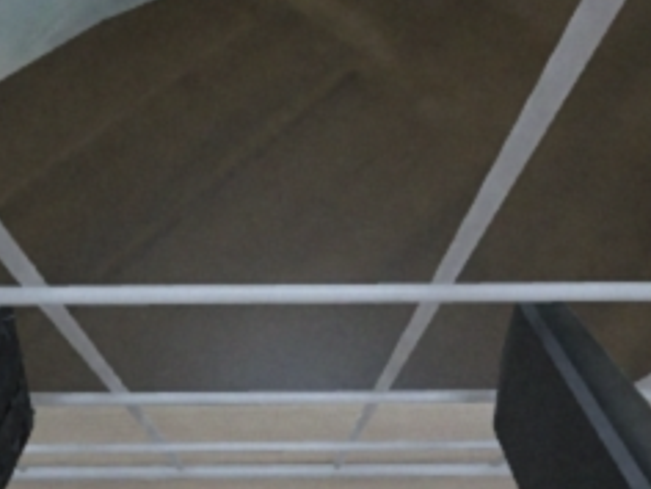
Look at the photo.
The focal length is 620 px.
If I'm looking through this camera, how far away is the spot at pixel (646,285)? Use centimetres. 7.8cm, roughly.
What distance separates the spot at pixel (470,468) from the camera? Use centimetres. 21.3cm, roughly.
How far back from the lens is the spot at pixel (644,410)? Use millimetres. Estimated at 74mm.
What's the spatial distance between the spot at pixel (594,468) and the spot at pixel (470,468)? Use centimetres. Approximately 14.7cm.
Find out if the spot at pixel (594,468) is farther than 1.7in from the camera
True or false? True.
